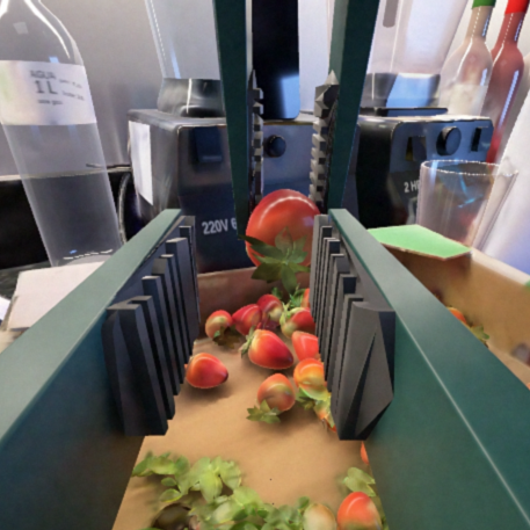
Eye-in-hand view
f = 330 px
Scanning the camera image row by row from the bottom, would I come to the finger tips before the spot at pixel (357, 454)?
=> no
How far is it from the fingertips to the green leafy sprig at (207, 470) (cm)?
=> approximately 13.3 centimeters
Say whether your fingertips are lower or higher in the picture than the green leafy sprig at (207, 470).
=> higher
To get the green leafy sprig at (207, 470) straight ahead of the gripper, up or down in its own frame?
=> down
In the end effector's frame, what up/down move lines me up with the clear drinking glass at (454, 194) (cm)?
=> 3.4 centimeters down
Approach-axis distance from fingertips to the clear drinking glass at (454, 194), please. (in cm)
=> approximately 21.6 centimeters
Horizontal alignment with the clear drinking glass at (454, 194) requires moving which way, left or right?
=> right
